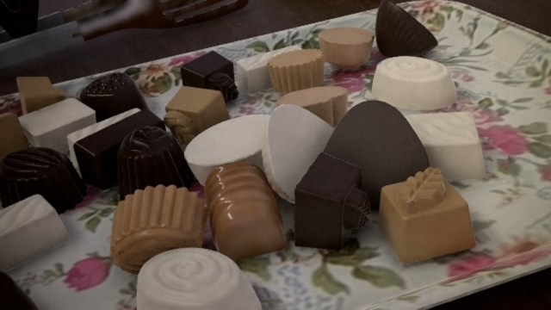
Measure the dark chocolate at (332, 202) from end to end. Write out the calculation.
True size ≈ 2.8 cm
Endpoints: (332, 156), (332, 250)
Size in the image = 250 - 156 = 94 px
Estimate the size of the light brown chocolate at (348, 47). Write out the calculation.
True size ≈ 2.5 cm
Endpoints: (320, 47), (371, 47)
Size in the image = 371 - 320 = 51 px
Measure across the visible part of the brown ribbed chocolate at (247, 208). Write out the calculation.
True size ≈ 2.2 cm
Endpoints: (208, 218), (276, 202)
Size in the image = √((276 - 208)² + (218 - 202)²) = 70 px
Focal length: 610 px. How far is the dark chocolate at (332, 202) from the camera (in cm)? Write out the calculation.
Depth = focal length × true size / size in the image = 610 × 2.8 / 94 = 18.2 cm
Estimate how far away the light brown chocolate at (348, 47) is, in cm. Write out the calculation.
Depth = focal length × true size / size in the image = 610 × 2.5 / 51 = 29.9 cm
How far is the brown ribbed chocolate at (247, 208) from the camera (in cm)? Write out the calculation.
Depth = focal length × true size / size in the image = 610 × 2.2 / 70 = 19.2 cm
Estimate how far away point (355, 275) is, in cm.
17.0
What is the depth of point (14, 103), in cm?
30.2
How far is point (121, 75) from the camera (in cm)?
28.9
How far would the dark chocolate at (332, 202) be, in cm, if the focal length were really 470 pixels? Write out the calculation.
Depth = focal length × true size / size in the image = 470 × 2.8 / 94 = 14.0 cm
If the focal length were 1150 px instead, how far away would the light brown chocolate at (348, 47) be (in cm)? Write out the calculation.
Depth = focal length × true size / size in the image = 1150 × 2.5 / 51 = 56.4 cm
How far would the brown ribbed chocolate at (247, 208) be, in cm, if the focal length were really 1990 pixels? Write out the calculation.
Depth = focal length × true size / size in the image = 1990 × 2.2 / 70 = 62.5 cm
